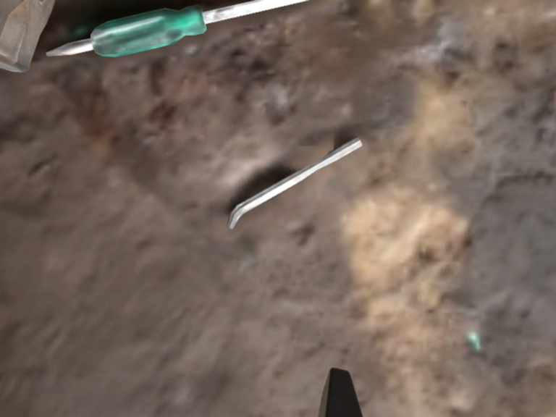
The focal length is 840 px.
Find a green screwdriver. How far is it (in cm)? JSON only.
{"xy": [142, 35], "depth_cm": 44.5}
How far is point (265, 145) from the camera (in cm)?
45.6
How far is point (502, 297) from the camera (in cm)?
44.9
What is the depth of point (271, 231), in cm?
45.5
